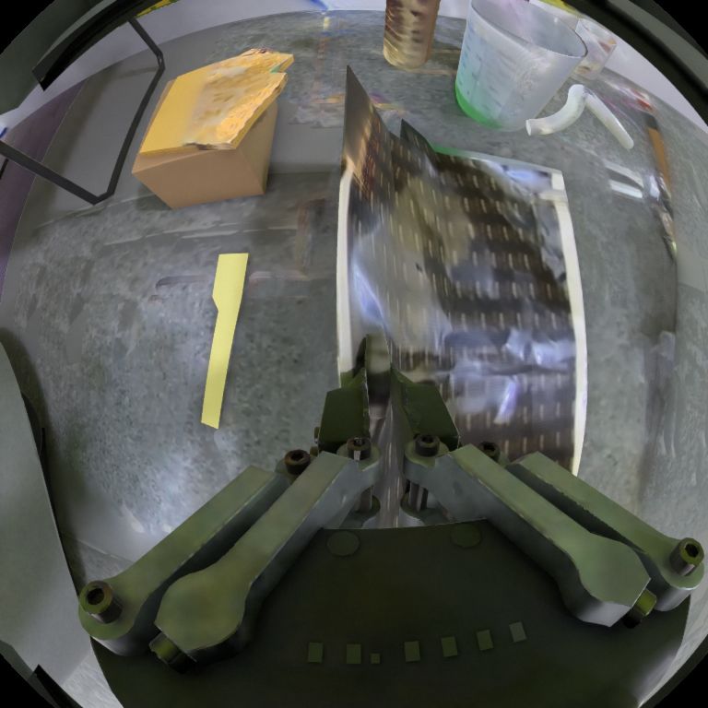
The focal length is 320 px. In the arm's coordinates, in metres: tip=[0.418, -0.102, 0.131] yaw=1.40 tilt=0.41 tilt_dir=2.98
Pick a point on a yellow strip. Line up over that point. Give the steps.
Yellow strip: at (225, 328)
Spot straight below the gripper: (370, 370)
Error right in the picture ≈ -0.131 m
Error up in the picture ≈ 0.040 m
Picture right, in the arm's axes = (cos(yaw), sin(yaw)) = (cos(1.40), sin(1.40)) = (0.170, 0.985)
Picture up, in the arm's axes = (-sin(yaw), cos(yaw)) = (-0.985, 0.170)
Move = error right · picture right + error up · picture up = -0.131 · (0.170, 0.985) + 0.040 · (-0.985, 0.170) = (-0.062, -0.122) m
Target = tip + move = (0.418, -0.102) + (-0.062, -0.122) = (0.356, -0.224) m
Distance to move = √((-0.062)² + (-0.122)²) = 0.137 m
Lined up before the move (within 0.02 m)? 0.137 ≥ 0.02, so no
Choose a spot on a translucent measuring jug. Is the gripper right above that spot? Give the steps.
Translucent measuring jug: at (517, 85)
Spot straight below the gripper: (370, 370)
Error right in the picture ≈ 0.151 m
Error up in the picture ≈ 0.265 m
Picture right, in the arm's axes = (cos(yaw), sin(yaw)) = (cos(1.40), sin(1.40)) = (0.170, 0.985)
Picture up, in the arm's axes = (-sin(yaw), cos(yaw)) = (-0.985, 0.170)
Move = error right · picture right + error up · picture up = 0.151 · (0.170, 0.985) + 0.265 · (-0.985, 0.170) = (-0.235, 0.194) m
Target = tip + move = (0.418, -0.102) + (-0.235, 0.194) = (0.183, 0.092) m
Distance to move = √((-0.235)² + 0.194²) = 0.305 m
Lined up (within 0.02 m)? 0.305 ≥ 0.02, so no
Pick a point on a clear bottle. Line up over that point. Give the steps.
Clear bottle: at (410, 41)
Spot straight below the gripper: (370, 370)
Error right in the picture ≈ 0.062 m
Error up in the picture ≈ 0.373 m
Picture right, in the arm's axes = (cos(yaw), sin(yaw)) = (cos(1.40), sin(1.40)) = (0.170, 0.985)
Picture up, in the arm's axes = (-sin(yaw), cos(yaw)) = (-0.985, 0.170)
Move = error right · picture right + error up · picture up = 0.062 · (0.170, 0.985) + 0.373 · (-0.985, 0.170) = (-0.357, 0.124) m
Target = tip + move = (0.418, -0.102) + (-0.357, 0.124) = (0.061, 0.022) m
Distance to move = √((-0.357)² + 0.124²) = 0.378 m
Lined up before the move (within 0.02 m)? 0.378 ≥ 0.02, so no
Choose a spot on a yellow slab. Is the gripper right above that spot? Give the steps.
Yellow slab: at (201, 121)
Spot straight below the gripper: (370, 370)
Error right in the picture ≈ -0.137 m
Error up in the picture ≈ 0.211 m
Picture right, in the arm's axes = (cos(yaw), sin(yaw)) = (cos(1.40), sin(1.40)) = (0.170, 0.985)
Picture up, in the arm's axes = (-sin(yaw), cos(yaw)) = (-0.985, 0.170)
Move = error right · picture right + error up · picture up = -0.137 · (0.170, 0.985) + 0.211 · (-0.985, 0.170) = (-0.231, -0.099) m
Target = tip + move = (0.418, -0.102) + (-0.231, -0.099) = (0.187, -0.201) m
Distance to move = √((-0.231)² + (-0.099)²) = 0.251 m
Lined up (within 0.02 m)? 0.251 ≥ 0.02, so no
